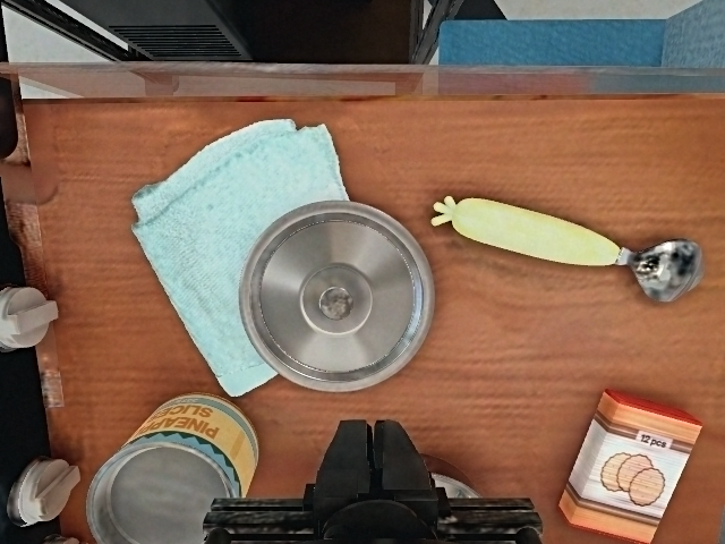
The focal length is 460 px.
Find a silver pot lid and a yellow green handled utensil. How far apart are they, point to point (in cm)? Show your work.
Silver pot lid: pixel (330, 275), depth ~ 23.2 cm
Yellow green handled utensil: pixel (491, 223), depth ~ 21.8 cm
Offset across the image ~ 8.1 cm
Depth offset = 23.2 - 21.8 = 1.4 cm
Straight-line distance = sqrt(offset across the image**2 + depth offset**2) = sqrt(8.1**2 + 1.4**2) = 8.2 cm
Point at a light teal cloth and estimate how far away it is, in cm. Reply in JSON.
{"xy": [250, 175], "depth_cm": 22.8}
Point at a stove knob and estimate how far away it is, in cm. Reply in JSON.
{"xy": [41, 495], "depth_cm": 23.2}
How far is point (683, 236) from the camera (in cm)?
24.0
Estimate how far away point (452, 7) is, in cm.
44.2
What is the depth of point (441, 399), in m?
0.255
